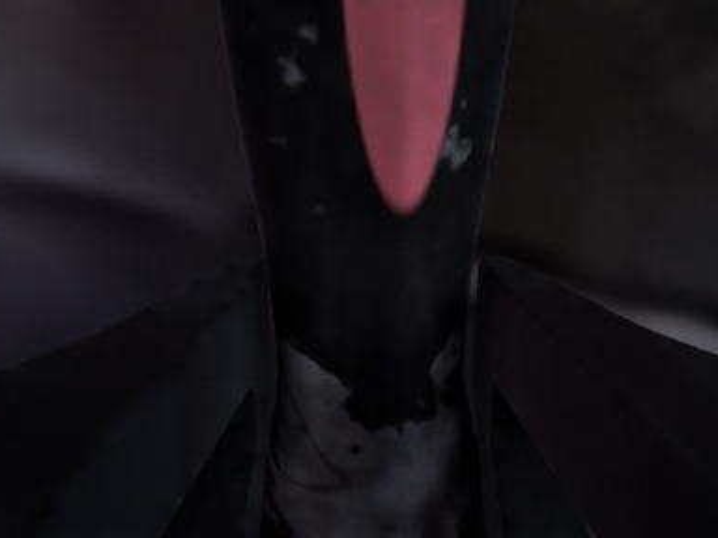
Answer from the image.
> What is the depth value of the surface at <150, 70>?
14.4 centimeters.
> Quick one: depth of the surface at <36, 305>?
15.7 centimeters.
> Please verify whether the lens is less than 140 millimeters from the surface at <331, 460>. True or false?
True.
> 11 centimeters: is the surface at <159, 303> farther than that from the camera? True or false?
False.
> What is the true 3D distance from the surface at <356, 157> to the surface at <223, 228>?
7.0 centimeters.
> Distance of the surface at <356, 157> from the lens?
8.4 centimeters.
